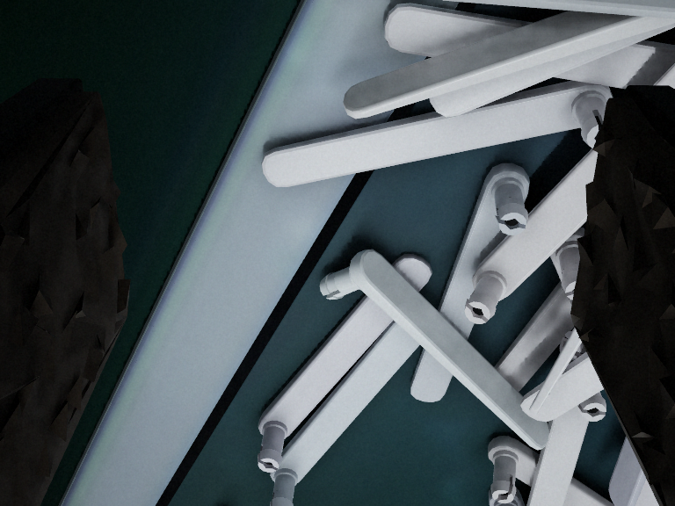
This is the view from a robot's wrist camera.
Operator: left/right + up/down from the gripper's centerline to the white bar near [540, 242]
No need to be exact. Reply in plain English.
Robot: Depth aside, aligning with the white bar near [540, 242] needs a move of 2 in right and 3 in down.
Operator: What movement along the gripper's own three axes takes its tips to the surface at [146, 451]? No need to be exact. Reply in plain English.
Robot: For the tool tip to get to the surface at [146, 451], move it 3 in left, 8 in down and 7 in forward.
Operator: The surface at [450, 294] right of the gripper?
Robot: Yes.
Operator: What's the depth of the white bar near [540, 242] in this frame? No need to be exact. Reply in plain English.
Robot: Looking through the camera, the white bar near [540, 242] is about 10 in away.
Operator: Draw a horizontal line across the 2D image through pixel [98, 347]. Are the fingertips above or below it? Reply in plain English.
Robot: The fingertips appear above pixel [98, 347] in the 2D image.
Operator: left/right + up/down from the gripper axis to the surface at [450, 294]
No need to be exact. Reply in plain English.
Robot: To line the gripper up with the surface at [450, 294] in its own frame, it should move 1 in right and 4 in down.
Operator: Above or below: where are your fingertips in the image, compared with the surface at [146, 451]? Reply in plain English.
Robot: The fingertips appear above the surface at [146, 451] in the image.
